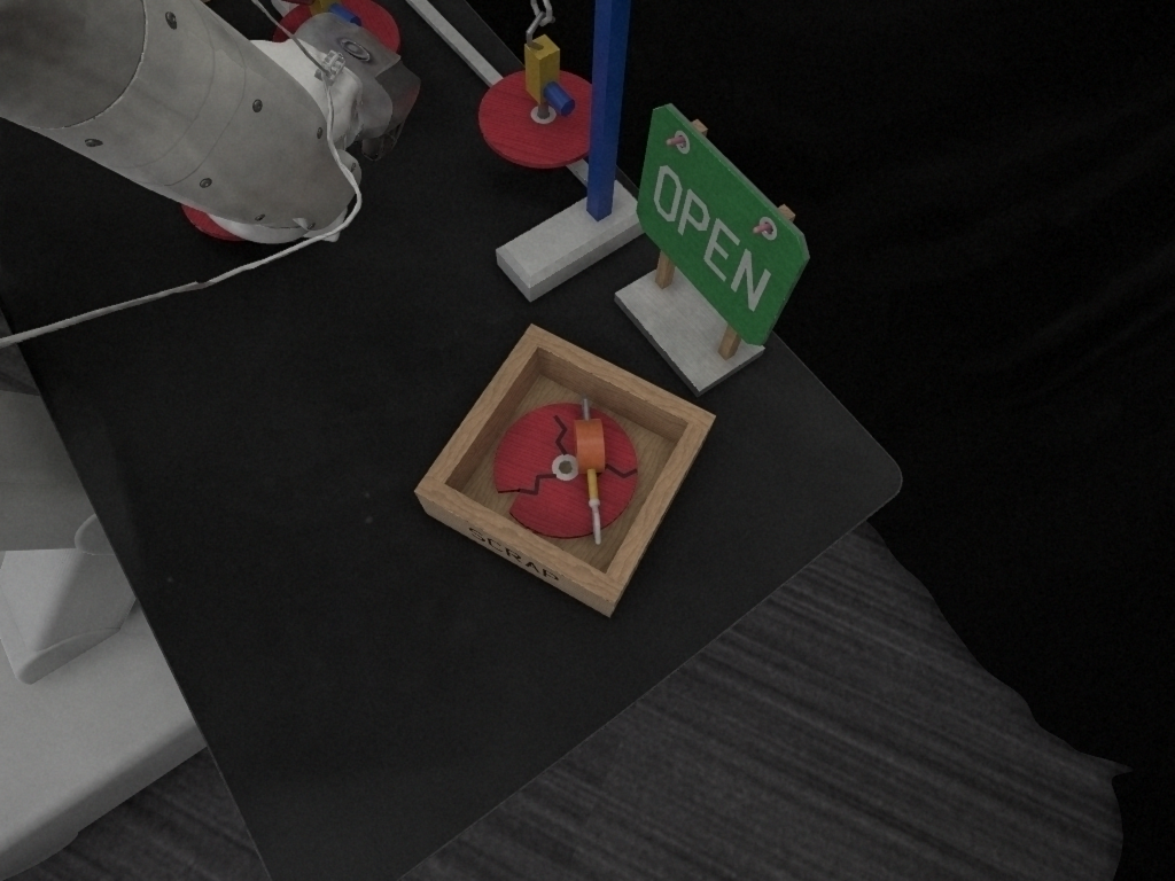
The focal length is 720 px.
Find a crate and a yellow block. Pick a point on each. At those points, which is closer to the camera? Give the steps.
Crate: pixel (444, 490), depth ≈ 56.0 cm
Yellow block: pixel (541, 47), depth ≈ 61.7 cm
Comparison: 56.0 < 61.7
Closer: crate
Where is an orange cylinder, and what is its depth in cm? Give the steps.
Location: (596, 462)
Edge pixels: (586, 392), (596, 543)
Size in pixels = √((596 − 586)² + (543 − 392)²) = 151 px
Physical size ≈ 12.9 cm
Distance from the camera = focal length × physical size / size in pixels = 720 × 12.9 / 151 = 61.5 cm
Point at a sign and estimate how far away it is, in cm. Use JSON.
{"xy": [761, 267], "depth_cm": 52.8}
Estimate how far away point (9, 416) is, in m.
0.77
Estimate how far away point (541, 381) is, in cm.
65.7
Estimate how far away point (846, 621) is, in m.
1.33
